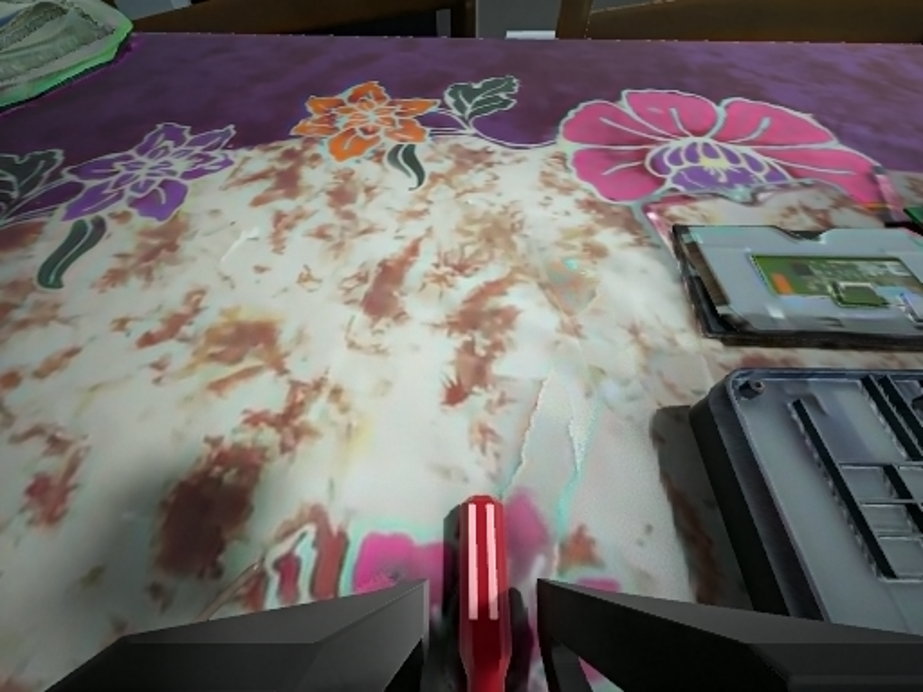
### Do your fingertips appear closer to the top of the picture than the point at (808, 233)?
no

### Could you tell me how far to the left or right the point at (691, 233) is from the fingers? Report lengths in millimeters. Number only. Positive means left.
-104

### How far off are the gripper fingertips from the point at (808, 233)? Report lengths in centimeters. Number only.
22.3

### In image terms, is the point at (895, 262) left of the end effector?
no

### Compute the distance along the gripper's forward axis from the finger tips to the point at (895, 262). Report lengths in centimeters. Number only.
4.9

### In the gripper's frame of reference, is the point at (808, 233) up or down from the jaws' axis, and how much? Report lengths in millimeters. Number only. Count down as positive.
-134

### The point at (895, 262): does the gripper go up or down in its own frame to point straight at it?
up

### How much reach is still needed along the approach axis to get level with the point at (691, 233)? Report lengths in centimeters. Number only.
6.0

